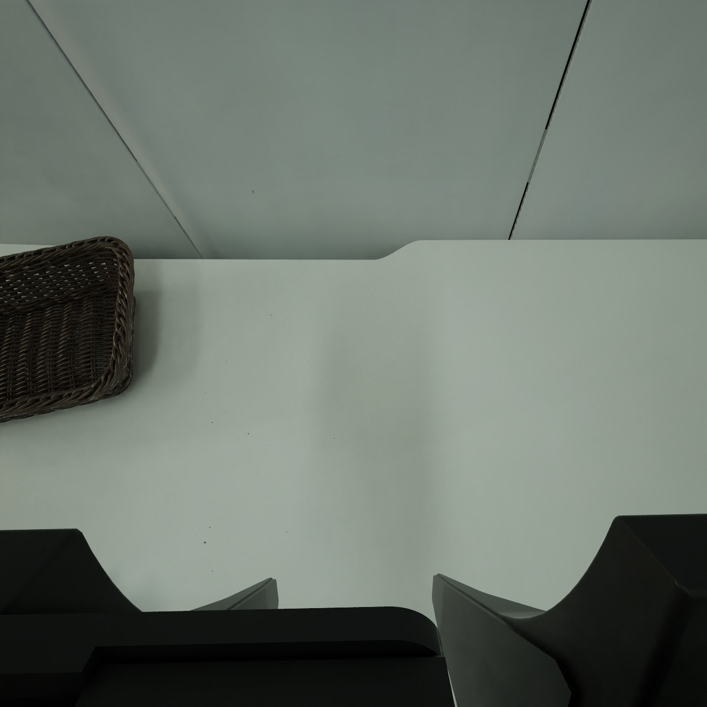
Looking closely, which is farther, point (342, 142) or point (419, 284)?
point (419, 284)

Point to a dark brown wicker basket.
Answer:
[110,246]

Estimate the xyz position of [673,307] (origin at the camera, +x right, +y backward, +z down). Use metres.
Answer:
(0.335, -0.445, -0.048)

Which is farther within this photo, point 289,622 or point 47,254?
point 47,254

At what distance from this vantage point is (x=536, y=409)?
41.6cm

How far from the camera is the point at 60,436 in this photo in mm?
456

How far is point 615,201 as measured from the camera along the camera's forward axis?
438 mm

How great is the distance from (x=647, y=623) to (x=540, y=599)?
0.373 metres

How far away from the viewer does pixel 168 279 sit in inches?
20.86

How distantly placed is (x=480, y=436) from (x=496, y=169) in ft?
0.852

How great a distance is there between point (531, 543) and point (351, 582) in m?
0.160

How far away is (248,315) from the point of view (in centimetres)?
49.6

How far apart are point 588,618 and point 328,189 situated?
0.463 m

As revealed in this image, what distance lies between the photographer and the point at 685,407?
0.402 meters

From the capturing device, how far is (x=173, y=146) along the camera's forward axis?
0.425 meters

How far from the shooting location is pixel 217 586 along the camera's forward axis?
0.380 meters

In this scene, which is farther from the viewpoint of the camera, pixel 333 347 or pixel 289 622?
pixel 333 347

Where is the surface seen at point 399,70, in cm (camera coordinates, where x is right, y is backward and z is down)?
(3.6, -33.9, -22.6)
